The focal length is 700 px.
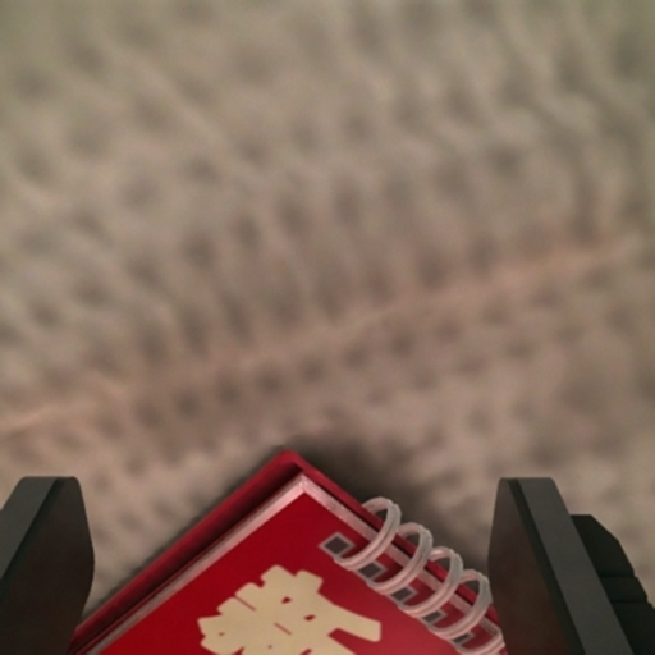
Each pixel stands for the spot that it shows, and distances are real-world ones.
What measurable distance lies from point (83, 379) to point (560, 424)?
8.2 cm

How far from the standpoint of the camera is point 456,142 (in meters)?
0.10

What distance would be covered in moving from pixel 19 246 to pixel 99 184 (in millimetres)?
17

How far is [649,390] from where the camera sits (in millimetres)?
117

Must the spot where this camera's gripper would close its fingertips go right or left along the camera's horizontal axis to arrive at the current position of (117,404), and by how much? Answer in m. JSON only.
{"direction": "left", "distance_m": 0.031}

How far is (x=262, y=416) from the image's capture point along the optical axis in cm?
12.2

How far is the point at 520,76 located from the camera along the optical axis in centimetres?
9.3

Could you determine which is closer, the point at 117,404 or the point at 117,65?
the point at 117,65

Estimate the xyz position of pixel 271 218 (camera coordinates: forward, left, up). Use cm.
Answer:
(10.4, 0.8, 1.6)

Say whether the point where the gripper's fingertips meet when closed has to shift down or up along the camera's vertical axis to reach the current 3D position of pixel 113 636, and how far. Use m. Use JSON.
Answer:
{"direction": "down", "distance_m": 0.027}

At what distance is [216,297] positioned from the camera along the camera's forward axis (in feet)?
0.36

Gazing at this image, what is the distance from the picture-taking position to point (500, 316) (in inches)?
4.37

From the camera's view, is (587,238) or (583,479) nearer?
(587,238)

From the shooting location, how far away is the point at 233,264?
0.352 feet

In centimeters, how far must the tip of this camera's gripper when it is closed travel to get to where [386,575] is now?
2.5

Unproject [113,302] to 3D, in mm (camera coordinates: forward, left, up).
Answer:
(111, 34, 4)

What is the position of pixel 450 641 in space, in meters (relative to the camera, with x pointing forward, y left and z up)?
(0.129, -0.023, -0.058)

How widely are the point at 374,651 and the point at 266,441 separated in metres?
0.04

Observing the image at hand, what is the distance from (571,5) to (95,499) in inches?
4.47

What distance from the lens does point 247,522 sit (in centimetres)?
11.7

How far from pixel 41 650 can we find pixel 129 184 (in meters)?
0.06

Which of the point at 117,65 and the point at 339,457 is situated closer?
the point at 117,65

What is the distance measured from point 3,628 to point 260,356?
0.05 meters

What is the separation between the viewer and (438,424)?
0.399ft

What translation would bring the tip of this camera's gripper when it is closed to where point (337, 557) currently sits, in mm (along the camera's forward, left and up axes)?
(11, -7, -8)
